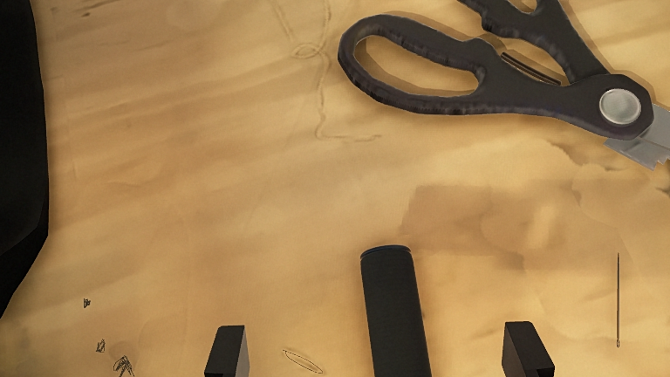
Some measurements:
What's the camera's distance to the black handled scissors located at (588, 79)? Round it.
About 27 centimeters from the camera.
Could you figure out which of the small black cylinder located at (392, 264) and point (37, 177) is farther away?
Point (37, 177) is the more distant one.
From the small black cylinder located at (392, 264), how far is the black handled scissors located at (588, 79)? Round it.
Straight line: 12 centimeters.
How much distance separates the camera from point (380, 98)? Round it.
Depth: 28 centimeters.
Estimate the true distance between point (591, 71) and point (542, 14). Round it.
Approximately 3 centimeters.
Find the distance between point (542, 14) and the camera. Round it.
Roughly 28 centimeters from the viewpoint.
How far is point (382, 88) from me, looking through this camera? Round it.
The camera is 28 centimeters from point (382, 88).
